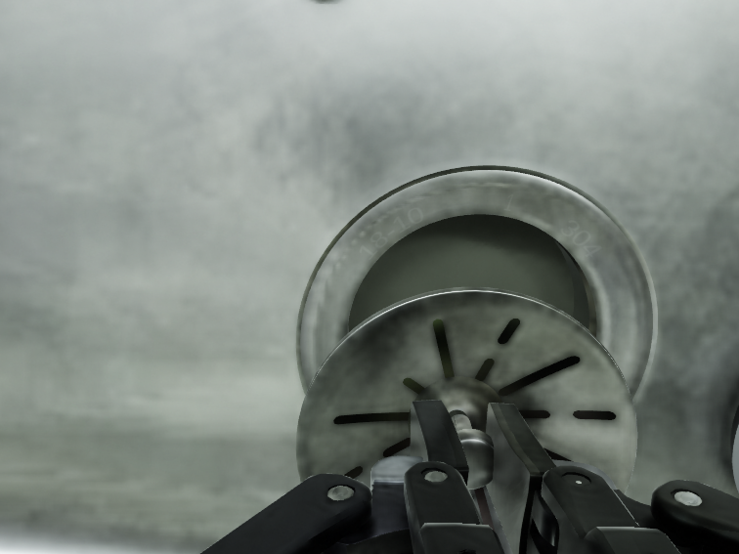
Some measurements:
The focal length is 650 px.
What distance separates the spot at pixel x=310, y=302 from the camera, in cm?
20.9 centimetres
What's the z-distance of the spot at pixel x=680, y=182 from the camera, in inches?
7.9 inches
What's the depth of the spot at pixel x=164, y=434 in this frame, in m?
0.224 metres
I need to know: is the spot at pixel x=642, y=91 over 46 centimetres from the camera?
no
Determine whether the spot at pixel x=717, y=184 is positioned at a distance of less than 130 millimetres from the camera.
no
